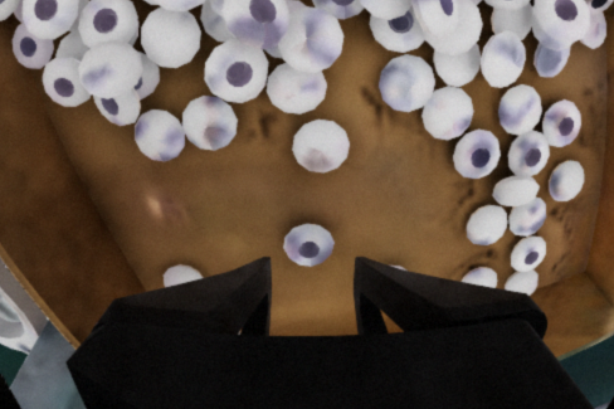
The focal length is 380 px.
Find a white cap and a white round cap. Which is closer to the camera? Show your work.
White cap: pixel (453, 103), depth ≈ 11.7 cm
White round cap: pixel (307, 249), depth ≈ 14.5 cm
Comparison: 11.7 < 14.5
Closer: white cap
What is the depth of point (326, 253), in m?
0.141
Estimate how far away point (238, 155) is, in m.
0.132
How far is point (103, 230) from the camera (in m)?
0.140
